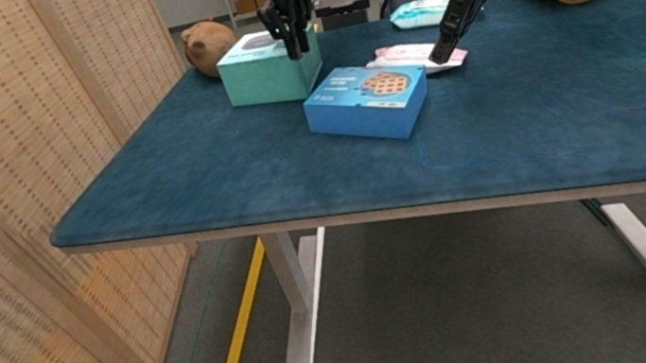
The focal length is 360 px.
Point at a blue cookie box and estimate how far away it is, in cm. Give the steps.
Pixel: (356, 110)
Endpoints: (305, 101), (423, 101)
Span in the image = 423 − 305 = 118 px
True span ≈ 18.6 cm
Distance = focal length × true span ÷ span in the image = 360 × 18.6 ÷ 118 = 56.7 cm
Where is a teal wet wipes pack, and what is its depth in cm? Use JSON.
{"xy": [405, 20], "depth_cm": 85.6}
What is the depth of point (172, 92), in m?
0.897
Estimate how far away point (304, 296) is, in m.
1.105
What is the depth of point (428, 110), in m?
0.568
